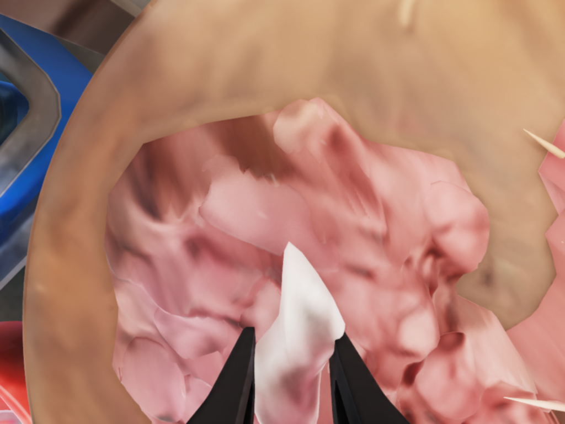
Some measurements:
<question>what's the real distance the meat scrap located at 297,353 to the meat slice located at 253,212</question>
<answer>Roughly 5.9 cm.</answer>
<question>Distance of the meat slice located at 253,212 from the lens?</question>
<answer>It's 15.8 cm away.</answer>
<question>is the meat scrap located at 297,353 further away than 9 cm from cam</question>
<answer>yes</answer>
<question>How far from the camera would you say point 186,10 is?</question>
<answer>Estimated at 18.1 cm.</answer>
